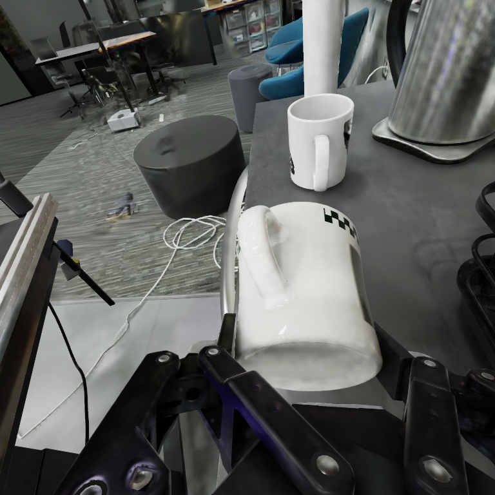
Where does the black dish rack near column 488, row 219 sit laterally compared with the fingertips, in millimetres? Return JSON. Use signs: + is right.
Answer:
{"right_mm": 124}
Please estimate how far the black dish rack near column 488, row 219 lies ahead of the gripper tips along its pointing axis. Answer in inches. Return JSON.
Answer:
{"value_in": 0.8}
